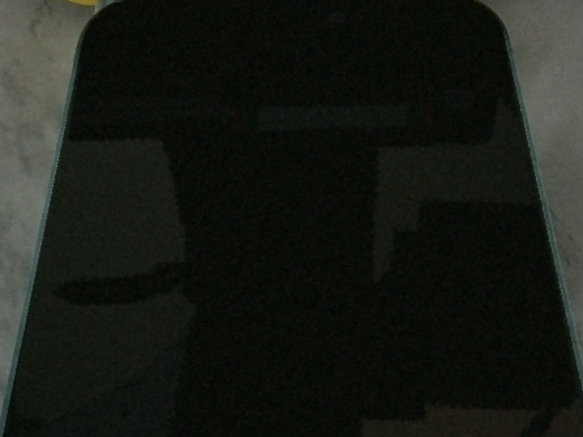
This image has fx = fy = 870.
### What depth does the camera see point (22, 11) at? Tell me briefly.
It's roughly 21.5 centimeters from the lens.

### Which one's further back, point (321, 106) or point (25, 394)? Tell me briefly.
It's point (321, 106).

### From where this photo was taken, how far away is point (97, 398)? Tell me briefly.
Maybe 10.4 centimeters.

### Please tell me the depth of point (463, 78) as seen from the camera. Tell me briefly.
I'd say 13.7 centimeters.

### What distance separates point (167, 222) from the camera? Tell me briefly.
It's about 12.0 centimeters away.

